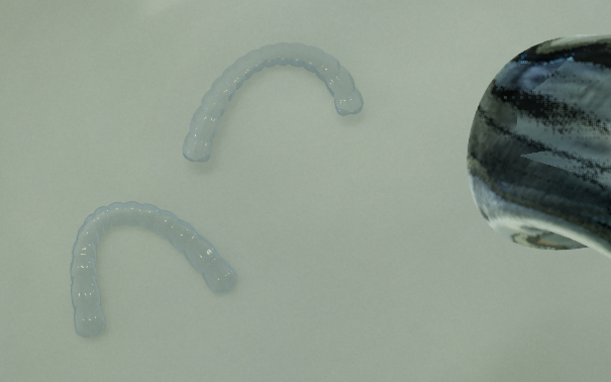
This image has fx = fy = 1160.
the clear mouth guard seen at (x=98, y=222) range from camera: 394mm.
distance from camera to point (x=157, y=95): 426mm.
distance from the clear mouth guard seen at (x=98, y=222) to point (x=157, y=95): 58mm.
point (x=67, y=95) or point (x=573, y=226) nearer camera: Point (x=573, y=226).
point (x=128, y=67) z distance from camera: 427mm.
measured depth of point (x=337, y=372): 385mm.
